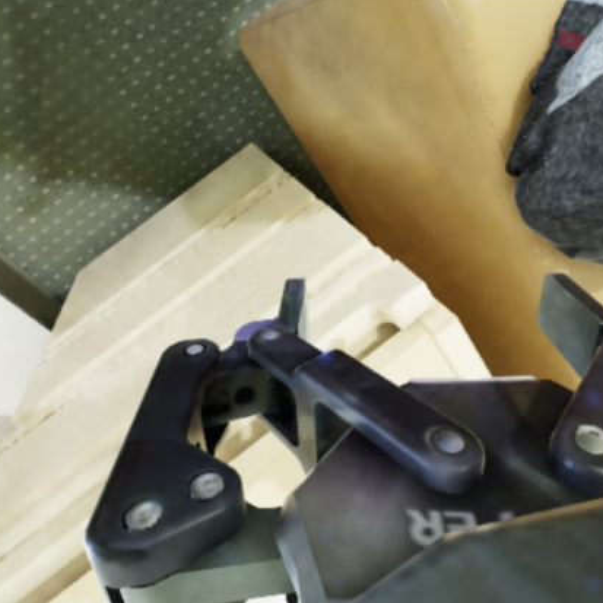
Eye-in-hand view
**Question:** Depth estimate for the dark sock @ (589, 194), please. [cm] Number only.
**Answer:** 22.5

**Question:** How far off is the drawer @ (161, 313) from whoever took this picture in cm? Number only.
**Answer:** 47.2

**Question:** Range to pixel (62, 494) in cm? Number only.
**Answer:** 33.1

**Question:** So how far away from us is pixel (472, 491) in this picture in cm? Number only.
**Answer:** 7.4

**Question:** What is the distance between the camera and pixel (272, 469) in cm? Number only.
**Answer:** 27.0

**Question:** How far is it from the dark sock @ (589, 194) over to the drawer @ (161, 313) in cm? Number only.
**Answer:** 39.2

